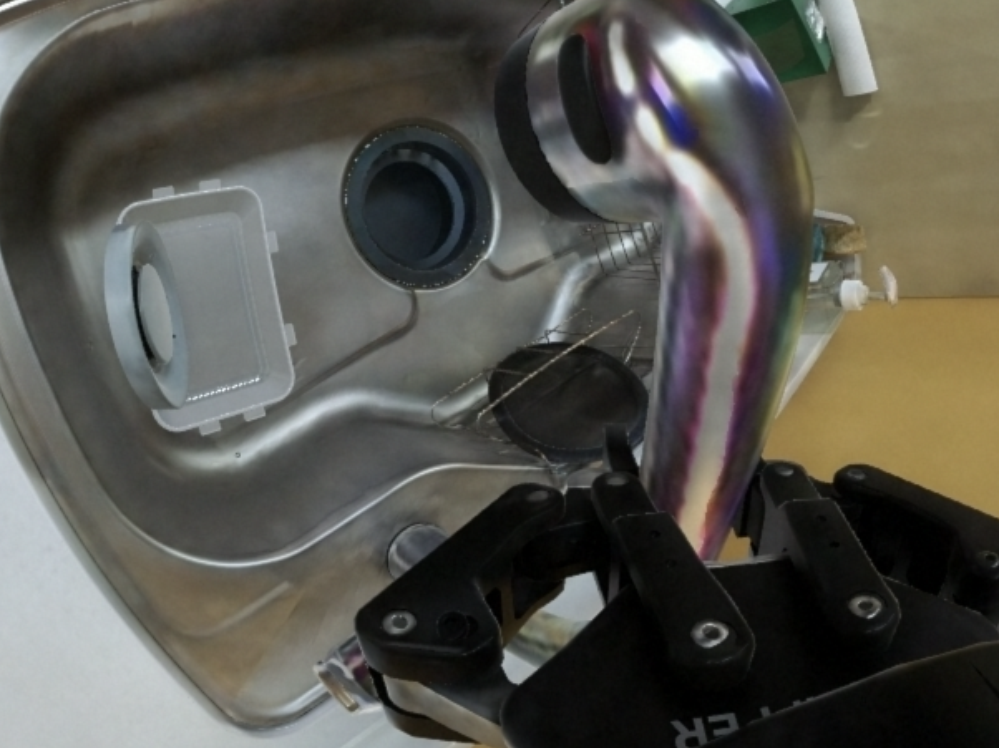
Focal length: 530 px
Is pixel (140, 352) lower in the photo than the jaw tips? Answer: no
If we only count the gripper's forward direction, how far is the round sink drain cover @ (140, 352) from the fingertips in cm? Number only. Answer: 9.2
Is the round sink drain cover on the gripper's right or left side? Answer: left
